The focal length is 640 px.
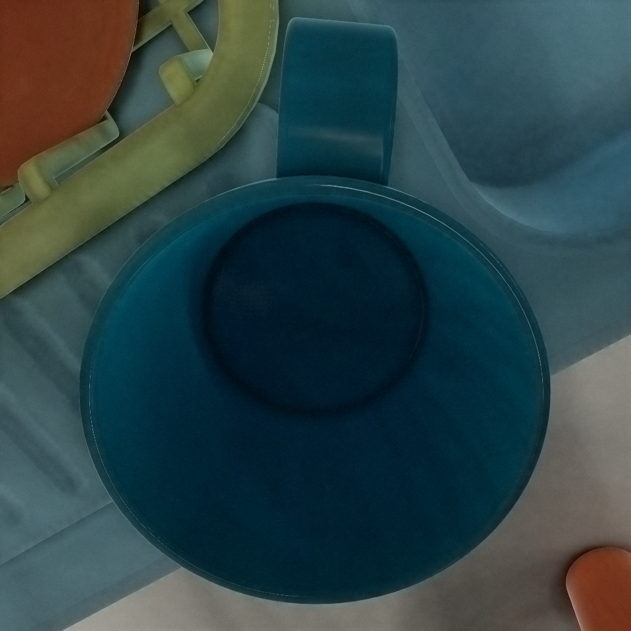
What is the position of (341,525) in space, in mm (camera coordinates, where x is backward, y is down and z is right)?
(-100, 33, 4)

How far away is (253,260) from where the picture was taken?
0.11 metres

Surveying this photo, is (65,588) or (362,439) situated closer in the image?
(362,439)

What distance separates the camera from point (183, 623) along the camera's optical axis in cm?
27.5

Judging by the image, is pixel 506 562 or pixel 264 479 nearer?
pixel 264 479

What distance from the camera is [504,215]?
117mm

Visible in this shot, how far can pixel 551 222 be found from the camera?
12.7cm

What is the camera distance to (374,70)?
0.07m

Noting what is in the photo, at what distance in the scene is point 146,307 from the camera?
0.299ft

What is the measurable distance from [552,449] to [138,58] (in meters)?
0.20

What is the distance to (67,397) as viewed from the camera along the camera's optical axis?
0.12m

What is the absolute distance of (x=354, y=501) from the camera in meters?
0.10

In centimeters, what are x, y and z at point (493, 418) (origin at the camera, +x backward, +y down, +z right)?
(-9.2, 1.5, 2.6)

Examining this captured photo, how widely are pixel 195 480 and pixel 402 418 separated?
1.50 inches

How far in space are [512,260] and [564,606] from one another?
215 mm

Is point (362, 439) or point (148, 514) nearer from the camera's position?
point (148, 514)

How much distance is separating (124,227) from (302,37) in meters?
0.06
